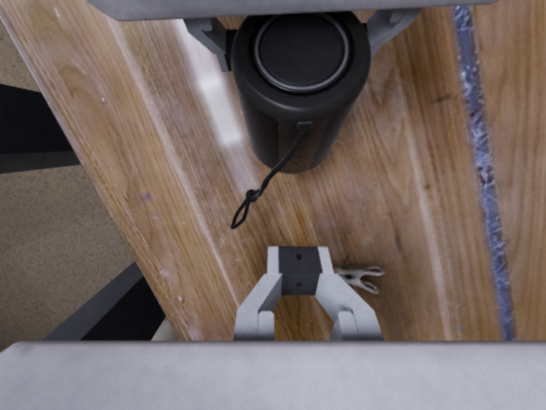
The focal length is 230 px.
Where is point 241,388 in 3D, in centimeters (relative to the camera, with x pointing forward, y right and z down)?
(6.2, -0.8, 4.8)

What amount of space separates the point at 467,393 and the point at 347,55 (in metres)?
0.144

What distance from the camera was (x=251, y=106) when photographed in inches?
5.17

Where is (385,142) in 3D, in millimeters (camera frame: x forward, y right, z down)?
(283, 136, -76)

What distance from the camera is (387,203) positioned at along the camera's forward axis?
11.93 inches

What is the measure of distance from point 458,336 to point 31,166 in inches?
36.79

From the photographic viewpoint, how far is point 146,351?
69 millimetres

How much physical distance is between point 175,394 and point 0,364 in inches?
2.07

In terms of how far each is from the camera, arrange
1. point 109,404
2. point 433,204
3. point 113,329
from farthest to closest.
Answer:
point 113,329
point 433,204
point 109,404

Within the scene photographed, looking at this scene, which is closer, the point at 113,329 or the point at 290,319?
the point at 290,319

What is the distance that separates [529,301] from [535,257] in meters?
0.072

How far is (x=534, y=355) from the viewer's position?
0.068m

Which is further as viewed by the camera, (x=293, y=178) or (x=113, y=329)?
(x=113, y=329)

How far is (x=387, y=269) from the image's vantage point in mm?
328

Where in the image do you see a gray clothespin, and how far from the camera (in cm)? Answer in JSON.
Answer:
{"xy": [355, 275], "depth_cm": 31.3}

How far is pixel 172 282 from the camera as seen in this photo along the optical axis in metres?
0.335

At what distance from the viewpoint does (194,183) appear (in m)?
0.298

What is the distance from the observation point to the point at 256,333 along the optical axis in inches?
3.13
